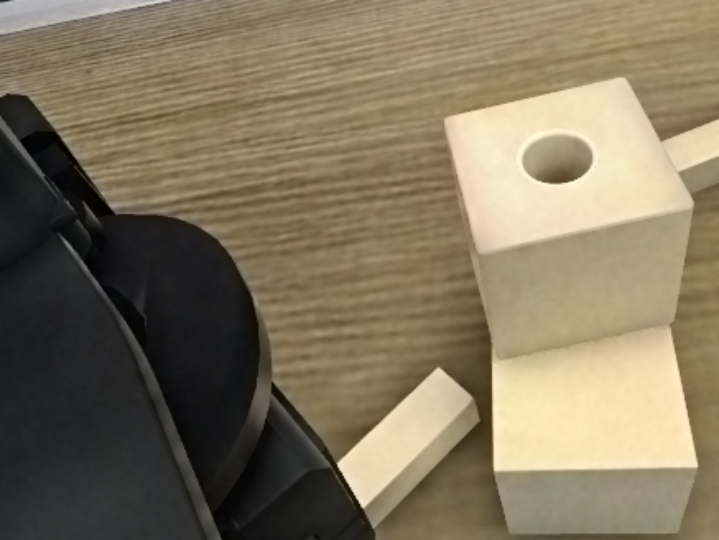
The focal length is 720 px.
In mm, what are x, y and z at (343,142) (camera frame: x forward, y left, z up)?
(205, 4, 37)

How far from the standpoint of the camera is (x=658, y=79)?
190mm

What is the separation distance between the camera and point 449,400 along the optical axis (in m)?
0.138

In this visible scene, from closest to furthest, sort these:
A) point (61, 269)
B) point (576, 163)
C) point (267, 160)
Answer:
point (61, 269) → point (576, 163) → point (267, 160)

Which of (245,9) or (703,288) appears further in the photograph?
(245,9)

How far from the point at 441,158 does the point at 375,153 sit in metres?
0.019

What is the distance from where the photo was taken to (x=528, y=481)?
4.35 inches

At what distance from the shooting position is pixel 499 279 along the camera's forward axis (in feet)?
0.328

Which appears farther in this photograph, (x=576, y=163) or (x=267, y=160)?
(x=267, y=160)

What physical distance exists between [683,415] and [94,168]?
0.181 meters

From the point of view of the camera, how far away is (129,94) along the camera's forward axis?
0.242 meters

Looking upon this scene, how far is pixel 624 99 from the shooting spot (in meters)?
0.105

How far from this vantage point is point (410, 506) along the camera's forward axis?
0.459 feet

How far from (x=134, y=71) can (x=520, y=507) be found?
0.197 metres

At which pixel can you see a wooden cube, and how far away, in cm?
(611,262), 9.9 cm

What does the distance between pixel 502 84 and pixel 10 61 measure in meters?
0.184

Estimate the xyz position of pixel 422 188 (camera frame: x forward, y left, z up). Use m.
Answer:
(0.187, -0.017, 0.021)

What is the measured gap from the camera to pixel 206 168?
211mm
